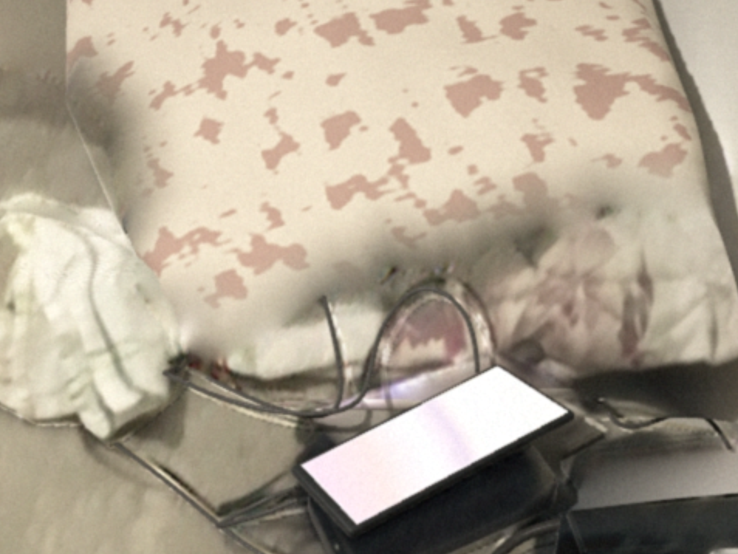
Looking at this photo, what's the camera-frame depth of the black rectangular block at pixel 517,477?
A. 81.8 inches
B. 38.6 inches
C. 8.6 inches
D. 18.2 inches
B
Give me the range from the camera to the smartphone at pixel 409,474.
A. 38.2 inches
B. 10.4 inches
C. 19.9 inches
A
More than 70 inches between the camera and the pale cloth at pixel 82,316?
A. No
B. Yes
A
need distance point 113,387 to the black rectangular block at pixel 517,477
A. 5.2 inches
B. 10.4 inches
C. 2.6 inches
B
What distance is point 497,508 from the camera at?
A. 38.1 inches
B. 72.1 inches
A
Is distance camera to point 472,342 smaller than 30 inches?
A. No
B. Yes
A
